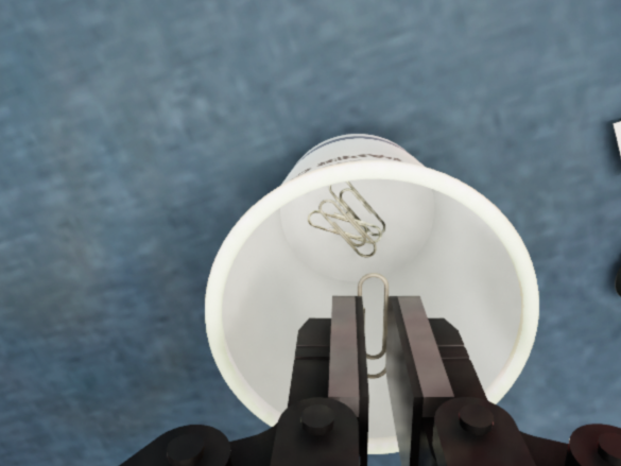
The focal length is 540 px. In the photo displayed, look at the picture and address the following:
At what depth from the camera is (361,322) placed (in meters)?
0.109

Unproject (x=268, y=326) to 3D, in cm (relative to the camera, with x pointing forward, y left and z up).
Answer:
(16.0, 1.2, -2.7)

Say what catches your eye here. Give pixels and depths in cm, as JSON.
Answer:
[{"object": "paper clip", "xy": [377, 356], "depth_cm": 12.8}]

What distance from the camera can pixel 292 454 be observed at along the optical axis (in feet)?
0.248

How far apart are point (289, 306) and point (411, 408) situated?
0.091 meters

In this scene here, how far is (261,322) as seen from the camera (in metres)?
0.158

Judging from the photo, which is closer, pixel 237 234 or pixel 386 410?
pixel 237 234

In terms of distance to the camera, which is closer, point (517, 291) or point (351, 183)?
point (517, 291)

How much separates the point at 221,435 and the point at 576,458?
50 millimetres

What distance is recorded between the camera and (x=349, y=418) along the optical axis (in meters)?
0.082

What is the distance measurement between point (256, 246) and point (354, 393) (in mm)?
81

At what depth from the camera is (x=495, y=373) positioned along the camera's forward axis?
134 millimetres

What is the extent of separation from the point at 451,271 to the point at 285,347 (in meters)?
0.059

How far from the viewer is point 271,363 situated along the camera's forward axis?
0.495ft

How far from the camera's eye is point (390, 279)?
0.204 metres

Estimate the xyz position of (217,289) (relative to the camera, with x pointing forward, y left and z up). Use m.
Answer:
(0.124, 0.021, -0.013)

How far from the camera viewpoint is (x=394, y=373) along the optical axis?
11.2 centimetres

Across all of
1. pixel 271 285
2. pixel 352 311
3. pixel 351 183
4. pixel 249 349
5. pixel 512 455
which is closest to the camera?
pixel 512 455
